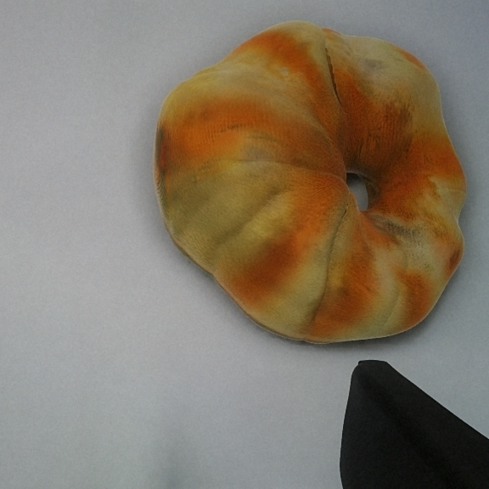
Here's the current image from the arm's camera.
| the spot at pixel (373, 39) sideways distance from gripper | Right 3.0 inches. |
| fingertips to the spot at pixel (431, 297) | 5.7 inches. |
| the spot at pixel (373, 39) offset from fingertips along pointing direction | 6.1 inches. |
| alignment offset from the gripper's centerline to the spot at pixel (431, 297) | Right 3.5 inches and down 1.3 inches. |
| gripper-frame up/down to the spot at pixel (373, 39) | Up 1.5 inches. |
